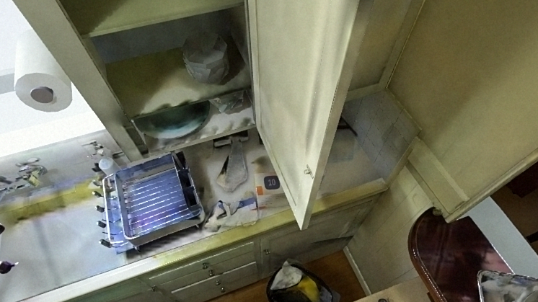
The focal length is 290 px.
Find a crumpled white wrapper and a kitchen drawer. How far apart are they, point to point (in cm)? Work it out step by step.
Crumpled white wrapper: pixel (248, 212), depth ≈ 120.5 cm
Kitchen drawer: pixel (226, 256), depth ≈ 130.7 cm
Offset across the image ≈ 22.8 cm
Depth offset = 130.7 - 120.5 = 10.2 cm
Straight-line distance = √(offset across the image² + depth offset²) = √(22.8² + 10.2²) = 25.0 cm
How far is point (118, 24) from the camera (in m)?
0.637
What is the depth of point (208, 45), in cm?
90.3
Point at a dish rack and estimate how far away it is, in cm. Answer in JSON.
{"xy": [197, 219], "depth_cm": 112.1}
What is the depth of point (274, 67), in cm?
62.9
